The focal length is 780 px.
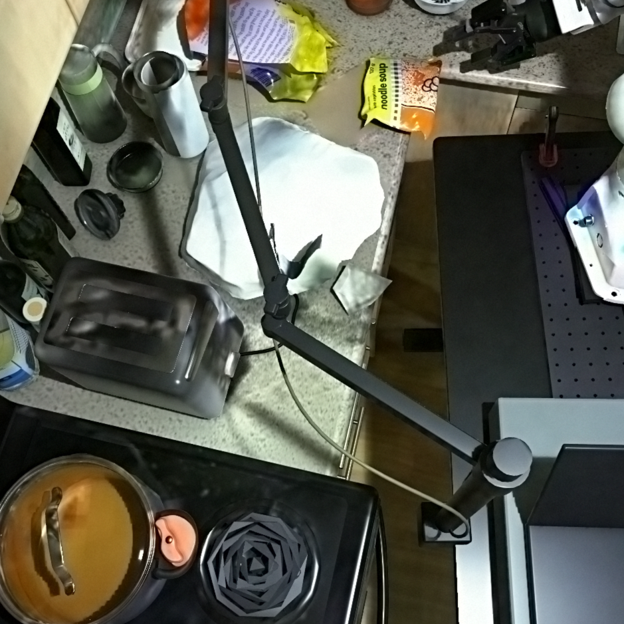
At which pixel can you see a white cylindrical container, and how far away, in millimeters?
(169, 75), 1305 millimeters

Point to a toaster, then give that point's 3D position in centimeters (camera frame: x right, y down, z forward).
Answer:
[105, 334], at (-29.8, 3.3, 111.0)

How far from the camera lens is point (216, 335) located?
3.796 feet

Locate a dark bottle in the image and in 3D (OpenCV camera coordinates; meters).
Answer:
(57, 147), at (-0.429, -0.276, 1.299)

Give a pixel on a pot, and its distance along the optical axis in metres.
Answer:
[168,565], 0.974 metres

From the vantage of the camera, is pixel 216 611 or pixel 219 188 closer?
pixel 216 611

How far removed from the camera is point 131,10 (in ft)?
5.13

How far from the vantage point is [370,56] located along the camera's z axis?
148.4cm

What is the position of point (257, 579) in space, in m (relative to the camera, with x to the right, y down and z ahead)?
(-0.077, 0.380, 1.093)

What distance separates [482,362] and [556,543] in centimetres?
31.5

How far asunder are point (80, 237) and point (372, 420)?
3.354 feet

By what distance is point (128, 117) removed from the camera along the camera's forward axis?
1.47 metres

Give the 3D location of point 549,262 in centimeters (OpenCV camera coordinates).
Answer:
(38.9, -8.0, 130.0)

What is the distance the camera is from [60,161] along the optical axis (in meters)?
1.34

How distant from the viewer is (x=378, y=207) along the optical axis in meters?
1.21

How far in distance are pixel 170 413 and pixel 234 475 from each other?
0.539 feet

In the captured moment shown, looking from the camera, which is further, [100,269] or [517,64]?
[517,64]

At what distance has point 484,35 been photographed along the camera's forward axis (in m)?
1.49

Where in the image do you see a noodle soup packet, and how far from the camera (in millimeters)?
(410, 107), 1387 millimeters

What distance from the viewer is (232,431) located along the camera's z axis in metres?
1.23

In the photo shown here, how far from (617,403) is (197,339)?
23.92 inches

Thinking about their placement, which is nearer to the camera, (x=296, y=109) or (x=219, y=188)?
(x=219, y=188)
